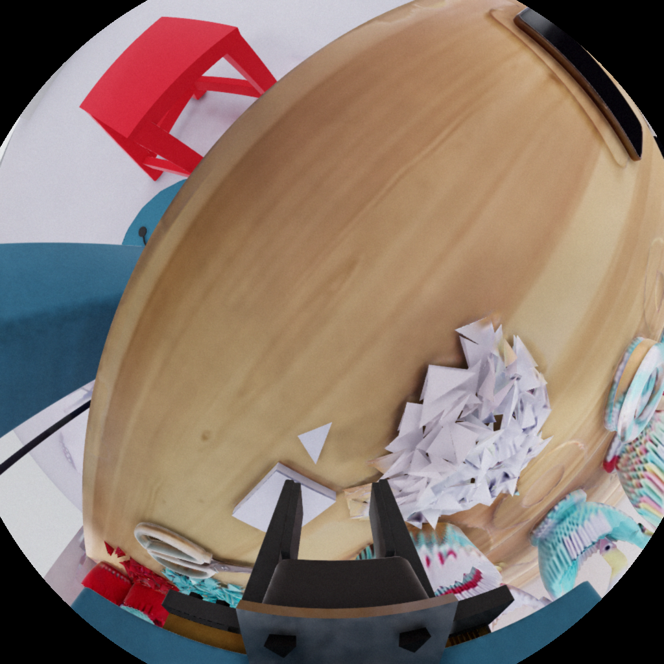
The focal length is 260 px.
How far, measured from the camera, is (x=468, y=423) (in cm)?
11.9

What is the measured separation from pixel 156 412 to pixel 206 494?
2.75 inches

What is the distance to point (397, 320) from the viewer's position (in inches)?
4.62

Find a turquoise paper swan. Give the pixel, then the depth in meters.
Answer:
(550, 528), 0.151 meters

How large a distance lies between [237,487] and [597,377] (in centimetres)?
27.8

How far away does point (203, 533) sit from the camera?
159mm

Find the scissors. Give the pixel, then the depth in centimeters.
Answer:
[201, 567], 15.9 centimeters

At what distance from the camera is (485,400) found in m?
0.114

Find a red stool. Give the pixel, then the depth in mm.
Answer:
(163, 88), 281 mm

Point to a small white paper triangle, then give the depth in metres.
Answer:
(314, 449), 0.132 metres

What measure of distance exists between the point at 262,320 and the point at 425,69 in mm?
165

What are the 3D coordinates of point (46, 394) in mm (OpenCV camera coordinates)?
(-300, 66, 150)

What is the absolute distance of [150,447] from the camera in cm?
13.7

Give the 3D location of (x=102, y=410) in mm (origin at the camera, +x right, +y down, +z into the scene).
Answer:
(-165, 56, 131)

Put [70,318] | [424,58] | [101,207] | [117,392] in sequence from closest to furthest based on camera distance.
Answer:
1. [424,58]
2. [117,392]
3. [70,318]
4. [101,207]

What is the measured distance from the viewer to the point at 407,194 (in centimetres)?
10.4

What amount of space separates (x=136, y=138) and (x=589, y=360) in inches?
29.67

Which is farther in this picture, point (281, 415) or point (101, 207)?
point (101, 207)

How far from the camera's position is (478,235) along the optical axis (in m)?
0.108

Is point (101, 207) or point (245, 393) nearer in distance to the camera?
point (245, 393)

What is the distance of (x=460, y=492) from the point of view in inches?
5.13
